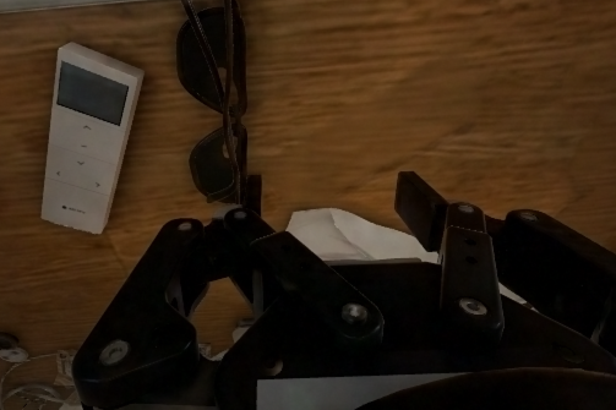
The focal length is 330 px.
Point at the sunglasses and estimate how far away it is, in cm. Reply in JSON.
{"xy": [196, 60], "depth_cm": 18.9}
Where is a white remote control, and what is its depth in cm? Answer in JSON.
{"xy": [108, 111], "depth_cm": 19.0}
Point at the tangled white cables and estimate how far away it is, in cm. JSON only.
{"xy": [0, 398], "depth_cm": 39.0}
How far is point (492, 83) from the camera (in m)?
0.205
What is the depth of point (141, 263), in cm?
9.3
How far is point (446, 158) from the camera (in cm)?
23.5
